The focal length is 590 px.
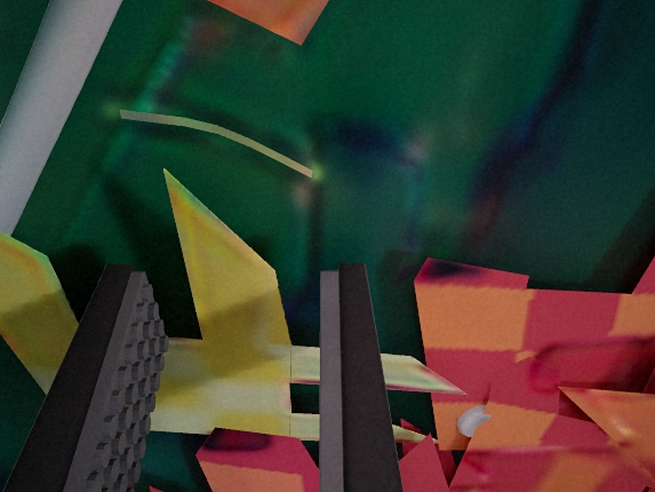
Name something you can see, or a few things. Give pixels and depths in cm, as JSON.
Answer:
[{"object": "yellow checkered fish", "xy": [242, 318], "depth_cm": 11.0}]

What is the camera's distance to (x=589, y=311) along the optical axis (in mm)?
141

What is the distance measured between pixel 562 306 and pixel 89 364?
105 millimetres

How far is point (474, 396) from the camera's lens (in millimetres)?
154

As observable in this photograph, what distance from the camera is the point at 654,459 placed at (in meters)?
0.168

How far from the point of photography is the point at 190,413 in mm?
148

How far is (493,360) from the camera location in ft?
0.478

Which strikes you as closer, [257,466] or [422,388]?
[422,388]

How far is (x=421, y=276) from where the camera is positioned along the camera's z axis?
4.85 inches

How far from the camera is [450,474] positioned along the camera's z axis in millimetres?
181

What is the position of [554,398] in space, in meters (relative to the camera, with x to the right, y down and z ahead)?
(0.060, 0.041, 0.156)

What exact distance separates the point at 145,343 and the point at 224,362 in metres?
0.031

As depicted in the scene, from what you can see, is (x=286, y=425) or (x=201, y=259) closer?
(x=201, y=259)

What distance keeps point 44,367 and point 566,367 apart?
0.127 meters

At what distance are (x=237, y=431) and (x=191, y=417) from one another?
15mm

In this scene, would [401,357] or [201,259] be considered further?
[401,357]

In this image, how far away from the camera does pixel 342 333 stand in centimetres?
8.8

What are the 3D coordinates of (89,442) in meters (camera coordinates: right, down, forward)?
(-0.031, 0.026, 0.076)
